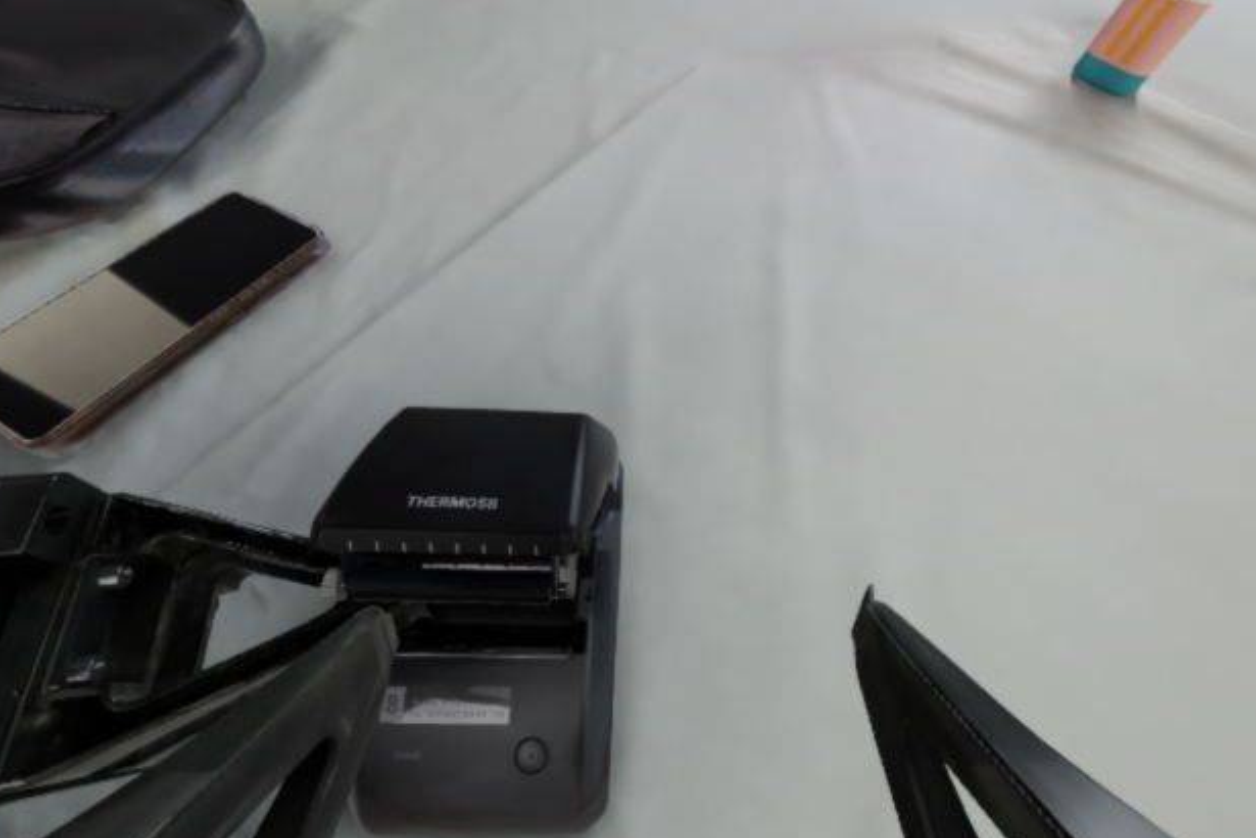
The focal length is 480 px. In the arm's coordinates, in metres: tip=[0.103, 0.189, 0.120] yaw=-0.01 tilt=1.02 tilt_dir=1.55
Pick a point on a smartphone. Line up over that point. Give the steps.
Smartphone: at (121, 346)
Where the gripper would land: (630, 649)
Error right in the picture ≈ -0.263 m
Error up in the picture ≈ 0.133 m
Picture right, in the arm's axes = (cos(yaw), sin(yaw)) = (cos(-0.01), sin(-0.01)) = (1.000, -0.010)
Picture up, in the arm's axes = (-sin(yaw), cos(yaw)) = (0.010, 1.000)
Move = error right × picture right + error up × picture up = -0.263 × (1.000, -0.010) + 0.133 × (0.010, 1.000) = (-0.262, 0.136) m
Goal = tip + move = (0.103, 0.189) + (-0.262, 0.136) = (-0.159, 0.325) m
Distance to move = √((-0.262)² + 0.136²) = 0.295 m
Already lined up (within 0.02 m)? 0.295 ≥ 0.02, so no
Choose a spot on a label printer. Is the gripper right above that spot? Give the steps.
Label printer: at (536, 722)
Where the gripper would land: (630, 649)
Error right in the picture ≈ -0.029 m
Error up in the picture ≈ -0.022 m
Picture right, in the arm's axes = (cos(yaw), sin(yaw)) = (cos(-0.01), sin(-0.01)) = (1.000, -0.010)
Picture up, in the arm's axes = (-sin(yaw), cos(yaw)) = (0.010, 1.000)
Move = error right × picture right + error up × picture up = -0.029 × (1.000, -0.010) + (-0.022) × (0.010, 1.000) = (-0.029, -0.022) m
Goal = tip + move = (0.103, 0.189) + (-0.029, -0.022) = (0.074, 0.167) m
Distance to move = √((-0.029)² + (-0.022)²) = 0.036 m
Lined up (within 0.02 m)? 0.036 ≥ 0.02, so no
